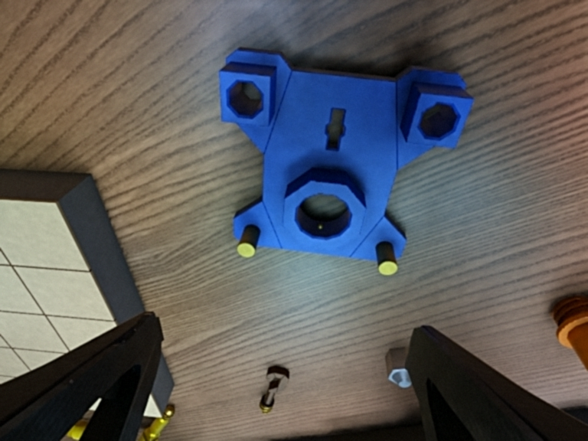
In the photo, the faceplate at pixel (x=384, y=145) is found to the right of the gripper.
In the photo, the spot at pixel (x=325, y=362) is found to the right of the gripper.
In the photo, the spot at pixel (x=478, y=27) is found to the right of the gripper.
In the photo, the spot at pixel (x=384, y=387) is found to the right of the gripper.
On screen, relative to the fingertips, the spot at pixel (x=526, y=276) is higher.
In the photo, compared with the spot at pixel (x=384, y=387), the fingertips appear higher.
